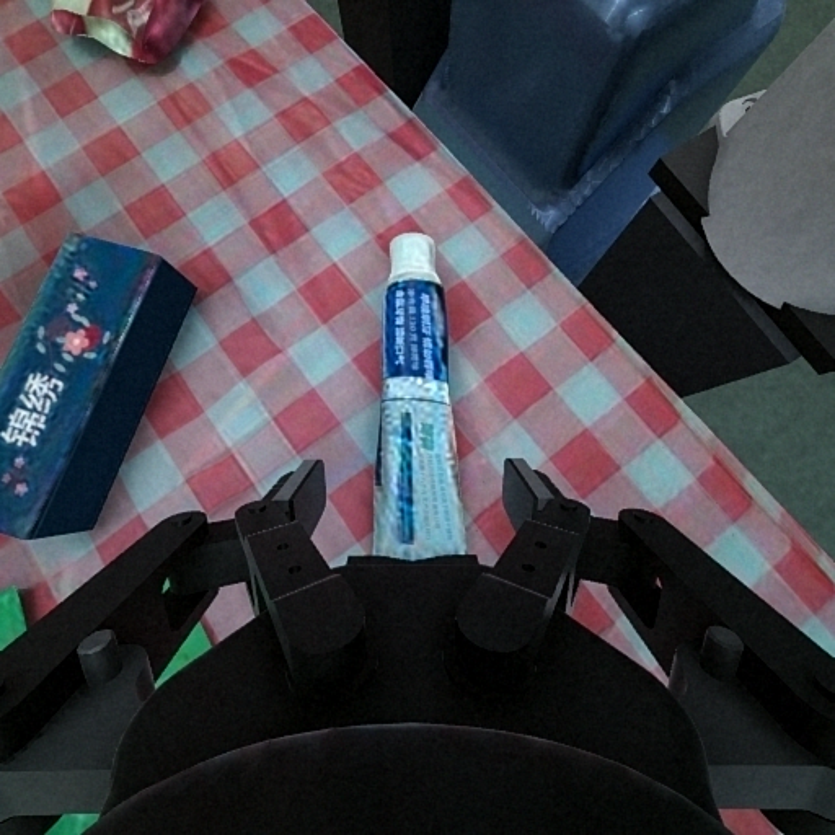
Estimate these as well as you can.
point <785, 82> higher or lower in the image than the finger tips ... Higher.
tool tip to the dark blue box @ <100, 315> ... 190 mm.
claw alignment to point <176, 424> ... Left by 145 mm; up by 2 mm.
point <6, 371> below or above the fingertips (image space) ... Above.
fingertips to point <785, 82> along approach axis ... 99 mm.
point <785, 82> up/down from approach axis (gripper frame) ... Up by 189 mm.
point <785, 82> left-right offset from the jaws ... Right by 203 mm.
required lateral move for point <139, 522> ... Left.
